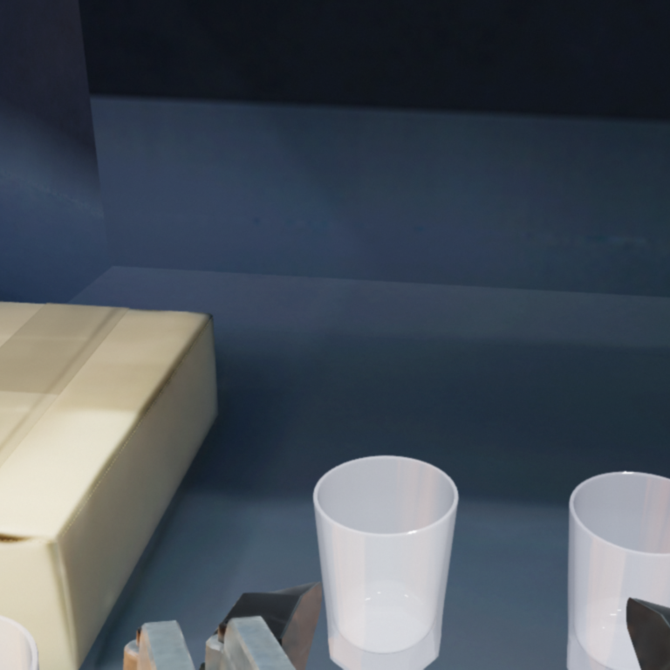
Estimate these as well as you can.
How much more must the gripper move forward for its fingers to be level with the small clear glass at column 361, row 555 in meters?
0.079
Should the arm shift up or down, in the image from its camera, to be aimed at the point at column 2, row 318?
up
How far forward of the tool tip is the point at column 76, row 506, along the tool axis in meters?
0.100
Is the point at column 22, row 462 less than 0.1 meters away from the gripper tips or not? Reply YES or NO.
NO
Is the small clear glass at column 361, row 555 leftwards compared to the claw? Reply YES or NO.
YES
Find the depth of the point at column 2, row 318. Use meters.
0.475
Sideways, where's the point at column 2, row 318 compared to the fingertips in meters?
left by 0.236
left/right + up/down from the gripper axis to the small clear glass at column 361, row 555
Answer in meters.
left by 0.035; down by 0.010
